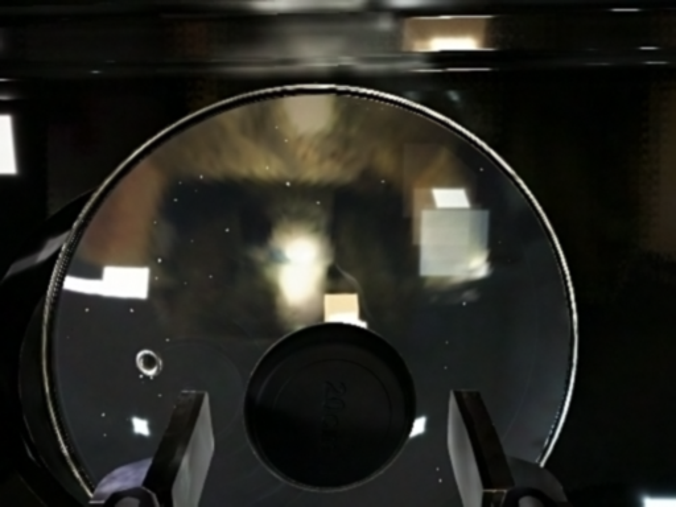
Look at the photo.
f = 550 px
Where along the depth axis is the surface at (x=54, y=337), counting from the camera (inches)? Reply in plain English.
I'd estimate 7.9 in.
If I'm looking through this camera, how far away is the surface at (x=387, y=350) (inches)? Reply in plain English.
It's roughly 6.3 in from the lens.
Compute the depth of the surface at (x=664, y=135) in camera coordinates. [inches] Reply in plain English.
Around 9.2 in.
